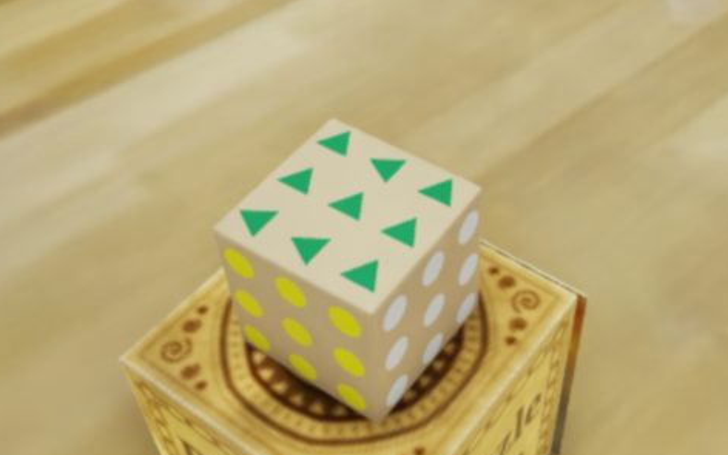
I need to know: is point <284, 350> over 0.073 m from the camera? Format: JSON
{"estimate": true}
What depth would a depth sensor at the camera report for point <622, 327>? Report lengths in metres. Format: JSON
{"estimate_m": 0.235}
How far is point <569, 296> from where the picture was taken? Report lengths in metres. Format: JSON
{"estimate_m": 0.170}
